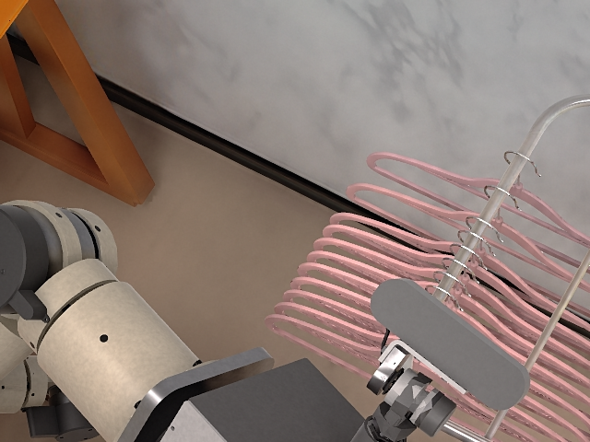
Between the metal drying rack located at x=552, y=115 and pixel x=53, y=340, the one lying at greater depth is the metal drying rack located at x=552, y=115.
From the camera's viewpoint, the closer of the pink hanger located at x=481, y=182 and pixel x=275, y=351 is the pink hanger located at x=481, y=182.
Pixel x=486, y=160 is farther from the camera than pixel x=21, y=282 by 3ft.
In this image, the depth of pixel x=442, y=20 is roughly 9ft.
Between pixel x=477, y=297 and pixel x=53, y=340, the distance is 2ft.
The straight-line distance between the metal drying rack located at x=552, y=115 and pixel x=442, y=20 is 1ft.
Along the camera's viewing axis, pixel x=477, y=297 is 9ft out.
